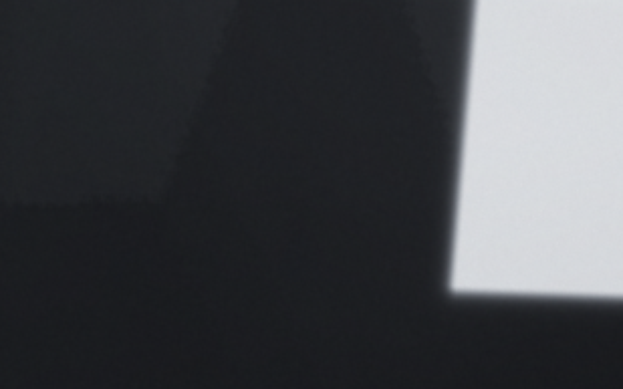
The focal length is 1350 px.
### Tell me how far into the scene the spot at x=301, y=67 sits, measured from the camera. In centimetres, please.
9

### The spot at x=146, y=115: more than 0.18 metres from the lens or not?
no

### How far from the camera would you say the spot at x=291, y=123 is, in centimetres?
9

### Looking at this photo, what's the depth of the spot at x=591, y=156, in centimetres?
9

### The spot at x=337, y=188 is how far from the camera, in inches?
4

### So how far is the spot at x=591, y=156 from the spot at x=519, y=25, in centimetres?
1

